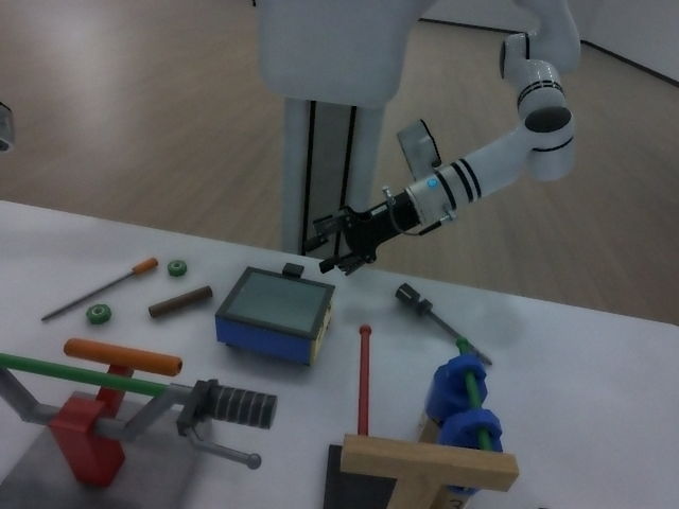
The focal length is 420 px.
What is the direct line distance between the rack located at [388, 481] and the rectangular panel located at [260, 318]? Measure in mm. -> Roughly 221 millimeters in a straight line.
which is nearer, the rectangular panel located at [260, 318] or the brown cylinder located at [185, 301] -> The rectangular panel, it seems.
Determine the distance from the brown cylinder located at [185, 301] to the collar located at [102, 314]. Measure in mm. -> Close to 101 millimeters.
